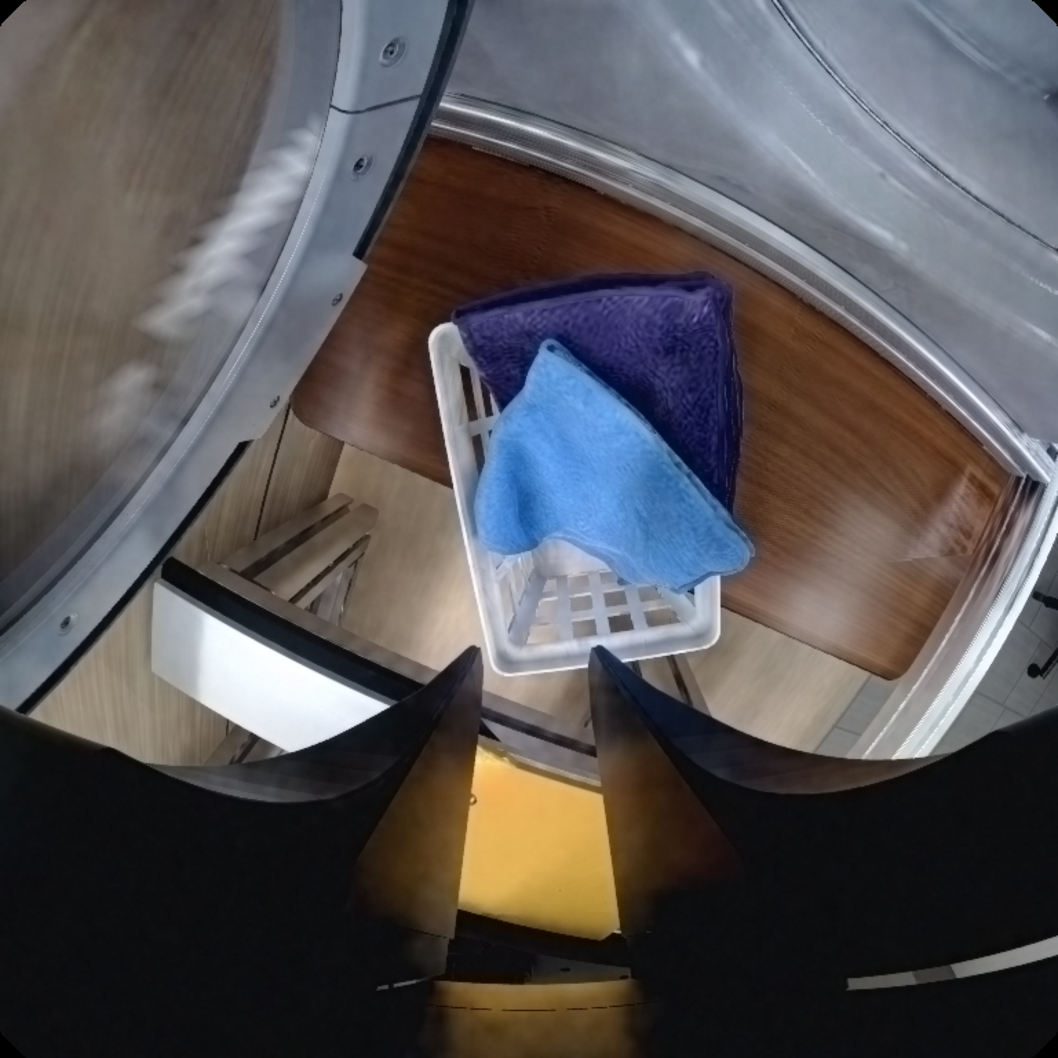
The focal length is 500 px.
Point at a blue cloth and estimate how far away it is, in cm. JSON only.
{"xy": [542, 482], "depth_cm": 19.7}
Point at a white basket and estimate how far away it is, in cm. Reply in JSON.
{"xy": [453, 409], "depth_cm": 19.2}
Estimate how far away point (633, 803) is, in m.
0.075
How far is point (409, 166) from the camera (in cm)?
11.3
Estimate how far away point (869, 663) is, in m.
0.275
